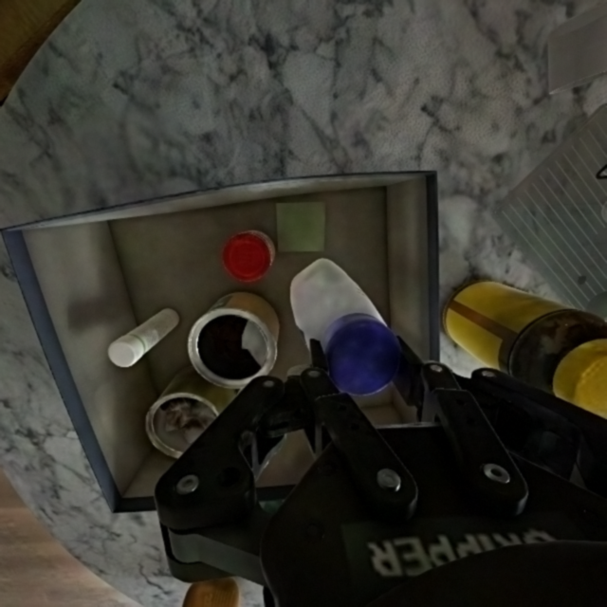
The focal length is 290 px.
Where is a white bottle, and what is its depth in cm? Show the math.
Position in the image: (315, 299)
Endpoints: (292, 312), (361, 289)
Size in the image = √((361 - 292)² + (312 - 289)²) = 73 px
Actual size ≈ 4.6 cm
Depth = focal length · actual size / size in the image = 290 · 4.6 / 73 = 18.3 cm
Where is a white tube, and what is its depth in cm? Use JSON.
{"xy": [166, 316], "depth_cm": 31.9}
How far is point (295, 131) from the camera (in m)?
0.29
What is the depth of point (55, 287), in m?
0.24
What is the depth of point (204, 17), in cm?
26.6
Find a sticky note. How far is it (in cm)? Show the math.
Position in the image: (296, 225)
Endpoints: (300, 202), (301, 251)
Size in the image = √((301 - 300)² + (251 - 202)²) = 49 px
Actual size ≈ 5.1 cm
Depth = focal length · actual size / size in the image = 290 · 5.1 / 49 = 30.2 cm
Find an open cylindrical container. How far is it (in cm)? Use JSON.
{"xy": [220, 352], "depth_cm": 33.4}
